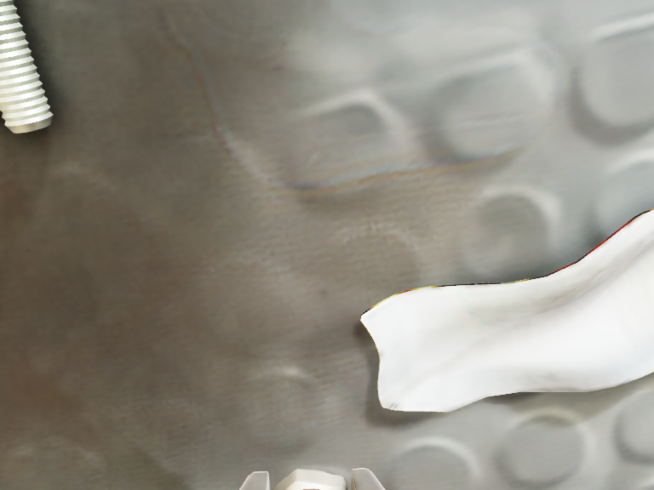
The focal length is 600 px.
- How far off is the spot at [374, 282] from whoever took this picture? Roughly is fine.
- around 13 cm
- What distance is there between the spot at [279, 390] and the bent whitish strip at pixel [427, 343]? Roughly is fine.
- around 4 cm
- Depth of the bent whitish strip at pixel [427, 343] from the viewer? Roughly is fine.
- around 14 cm
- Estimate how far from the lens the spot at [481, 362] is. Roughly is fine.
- around 14 cm
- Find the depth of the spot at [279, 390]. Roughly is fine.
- around 14 cm
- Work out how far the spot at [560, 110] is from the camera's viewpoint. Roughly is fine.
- around 12 cm
